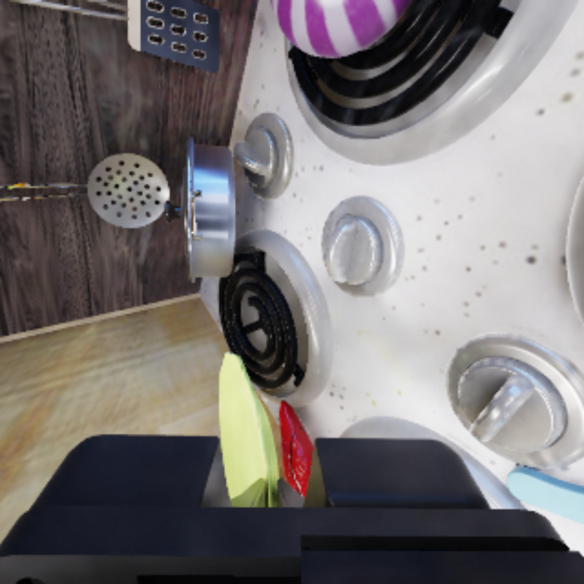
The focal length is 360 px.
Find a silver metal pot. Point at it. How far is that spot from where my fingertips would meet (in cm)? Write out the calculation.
Where the fingertips would meet: at (270, 486), depth: about 14.8 cm
Silver metal pot: at (219, 181), depth: about 20.6 cm
Forward = object depth - fingertip depth = 20.6 - 14.8 = 5.8 cm
Right of the fingertips: about -3.2 cm
Down from the fingertips: about -14.5 cm
Straight-line distance = sqrt(forward^2 + right^2 + down^2) = sqrt(5.8^2 + (-3.2)^2 + (-14.5)^2) = 15.9 cm
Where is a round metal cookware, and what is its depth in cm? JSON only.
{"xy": [170, 210], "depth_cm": 23.5}
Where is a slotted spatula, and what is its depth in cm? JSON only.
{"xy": [135, 24], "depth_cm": 17.8}
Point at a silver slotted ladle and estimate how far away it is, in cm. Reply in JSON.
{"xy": [92, 192], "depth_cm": 22.2}
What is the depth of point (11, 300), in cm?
26.5
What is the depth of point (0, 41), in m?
0.168
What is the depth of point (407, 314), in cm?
17.7
